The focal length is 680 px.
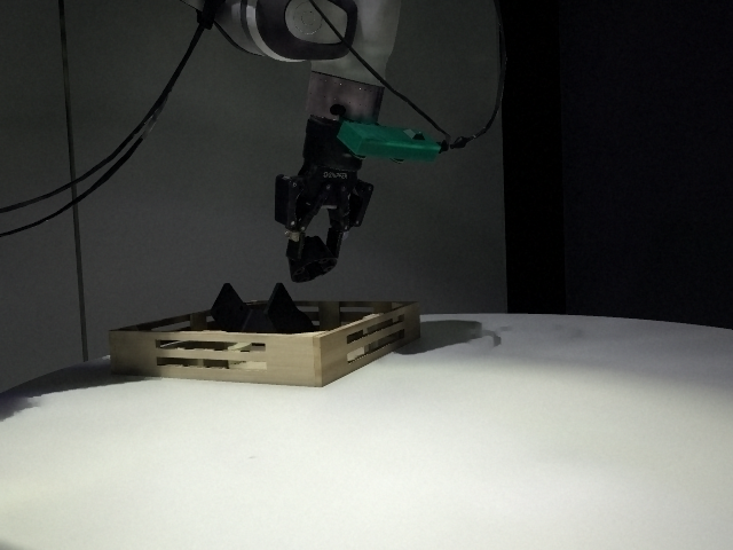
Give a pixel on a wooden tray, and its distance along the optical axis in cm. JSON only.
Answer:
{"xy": [369, 338], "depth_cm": 78.8}

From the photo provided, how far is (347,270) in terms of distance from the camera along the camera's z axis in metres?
1.51

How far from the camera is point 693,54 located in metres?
1.30

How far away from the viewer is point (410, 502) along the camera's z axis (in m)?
0.39

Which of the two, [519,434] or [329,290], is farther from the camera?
[329,290]

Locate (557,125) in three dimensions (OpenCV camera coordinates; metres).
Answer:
(0.478, -0.375, 1.698)

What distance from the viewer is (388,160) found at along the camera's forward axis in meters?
1.53

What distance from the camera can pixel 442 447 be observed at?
18.97 inches

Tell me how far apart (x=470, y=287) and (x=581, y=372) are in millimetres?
934

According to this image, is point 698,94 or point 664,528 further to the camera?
point 698,94

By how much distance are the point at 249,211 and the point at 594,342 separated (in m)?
0.81

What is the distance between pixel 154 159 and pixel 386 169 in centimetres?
50.3

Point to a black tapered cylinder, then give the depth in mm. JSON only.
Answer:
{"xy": [302, 270], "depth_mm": 843}

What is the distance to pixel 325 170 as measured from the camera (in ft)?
2.65

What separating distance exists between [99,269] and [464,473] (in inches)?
42.52

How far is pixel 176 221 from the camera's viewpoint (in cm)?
137.4

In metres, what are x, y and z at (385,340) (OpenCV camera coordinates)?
(0.026, 0.090, 0.929)

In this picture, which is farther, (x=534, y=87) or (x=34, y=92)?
(x=534, y=87)

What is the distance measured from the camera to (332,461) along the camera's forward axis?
464mm
